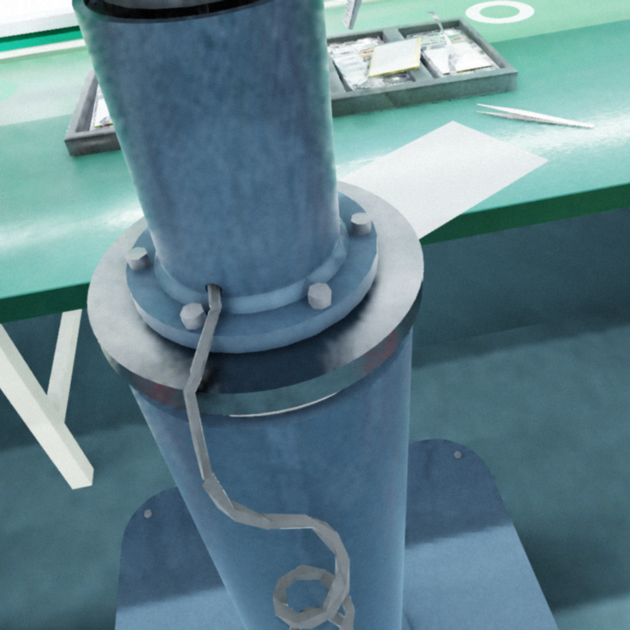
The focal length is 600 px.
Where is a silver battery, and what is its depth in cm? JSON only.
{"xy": [401, 59], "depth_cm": 70.6}
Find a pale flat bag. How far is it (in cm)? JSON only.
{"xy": [419, 191], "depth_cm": 54.4}
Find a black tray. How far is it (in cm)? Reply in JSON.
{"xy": [463, 87], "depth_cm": 66.4}
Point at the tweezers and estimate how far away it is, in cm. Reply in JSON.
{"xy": [520, 117], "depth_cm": 62.6}
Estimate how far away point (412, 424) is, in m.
1.23
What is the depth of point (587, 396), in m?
1.24
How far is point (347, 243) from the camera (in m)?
0.28
